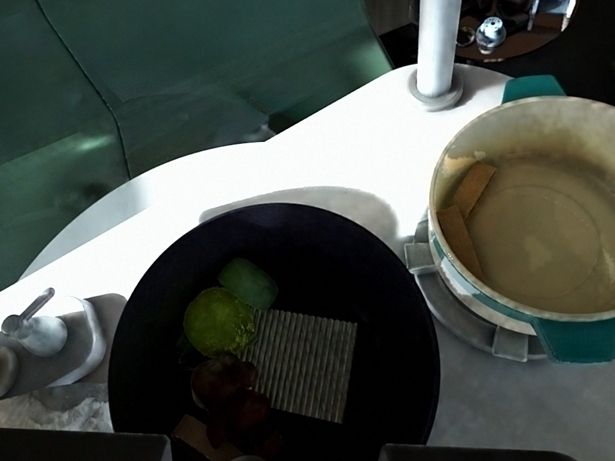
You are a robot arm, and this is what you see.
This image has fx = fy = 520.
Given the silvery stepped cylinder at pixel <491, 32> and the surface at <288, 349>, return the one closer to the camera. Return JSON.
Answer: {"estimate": "surface at <288, 349>"}
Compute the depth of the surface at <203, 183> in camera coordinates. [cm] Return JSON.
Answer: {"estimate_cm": 41.2}
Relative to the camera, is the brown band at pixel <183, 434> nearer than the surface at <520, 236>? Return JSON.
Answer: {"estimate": true}
